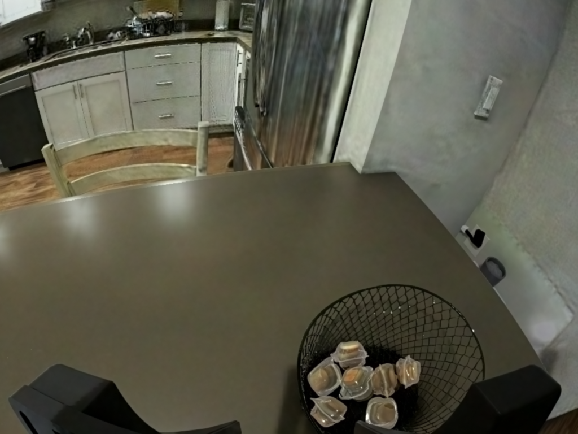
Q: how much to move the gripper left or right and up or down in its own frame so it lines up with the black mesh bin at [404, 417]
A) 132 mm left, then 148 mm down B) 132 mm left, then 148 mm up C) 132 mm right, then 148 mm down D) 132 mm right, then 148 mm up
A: C
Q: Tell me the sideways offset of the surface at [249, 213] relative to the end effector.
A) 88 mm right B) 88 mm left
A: B
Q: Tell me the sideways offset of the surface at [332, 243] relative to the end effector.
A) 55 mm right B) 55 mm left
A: A
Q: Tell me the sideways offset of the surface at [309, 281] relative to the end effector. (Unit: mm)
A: 15 mm right
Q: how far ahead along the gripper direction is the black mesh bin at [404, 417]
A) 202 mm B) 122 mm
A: B
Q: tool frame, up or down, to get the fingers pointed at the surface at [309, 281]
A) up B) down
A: B
